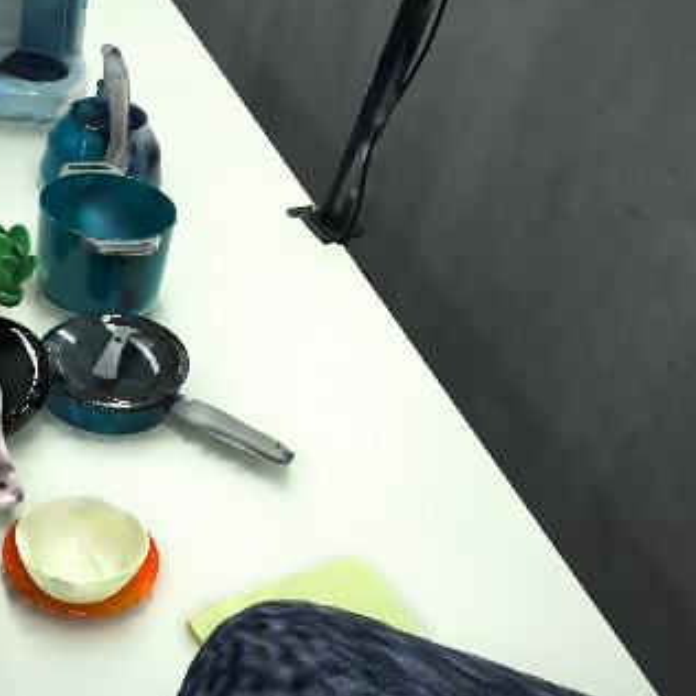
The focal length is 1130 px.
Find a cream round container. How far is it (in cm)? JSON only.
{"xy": [64, 545], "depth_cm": 73.1}
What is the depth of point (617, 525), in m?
1.112
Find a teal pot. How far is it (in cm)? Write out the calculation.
Position in the image: (120, 247)
Edge pixels: (35, 235), (171, 246)
Span in the image = sqrt((171 - 35)^2 + (246 - 235)^2) = 136 px
Physical span ≈ 11.0 cm
Distance from the camera = focal length * physical span / span in the image = 1130 * 11.0 / 136 = 91.4 cm
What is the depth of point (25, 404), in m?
0.791
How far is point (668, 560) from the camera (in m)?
1.053
